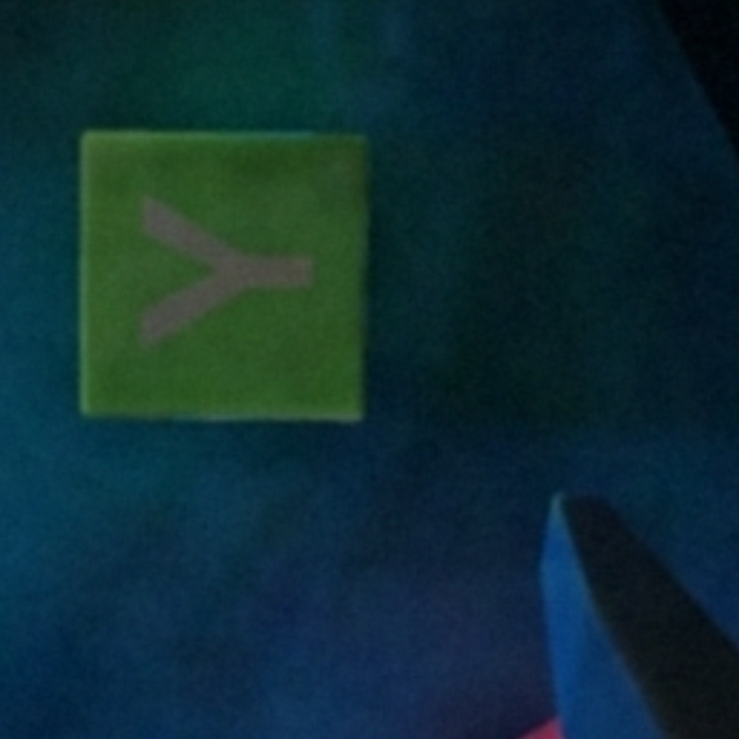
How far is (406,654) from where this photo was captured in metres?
0.189

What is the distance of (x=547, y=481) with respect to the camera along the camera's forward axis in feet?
0.617

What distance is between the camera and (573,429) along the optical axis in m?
0.187

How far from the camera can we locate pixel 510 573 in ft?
0.620

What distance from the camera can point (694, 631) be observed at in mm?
114

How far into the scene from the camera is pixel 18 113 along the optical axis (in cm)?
17.6

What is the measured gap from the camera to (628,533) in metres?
0.124

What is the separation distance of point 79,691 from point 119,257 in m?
0.065

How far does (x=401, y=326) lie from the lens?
18.3cm

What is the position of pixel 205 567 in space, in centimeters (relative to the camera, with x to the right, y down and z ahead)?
(-2.1, 2.5, 18.4)

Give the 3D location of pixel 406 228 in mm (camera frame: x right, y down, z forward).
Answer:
(4, -17, 181)

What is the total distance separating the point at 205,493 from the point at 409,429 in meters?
0.027

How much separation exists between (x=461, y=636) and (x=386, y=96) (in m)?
0.069

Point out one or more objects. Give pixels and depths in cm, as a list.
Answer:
- green cube (225, 317): 15.1 cm

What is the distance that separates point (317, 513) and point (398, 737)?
3.1cm
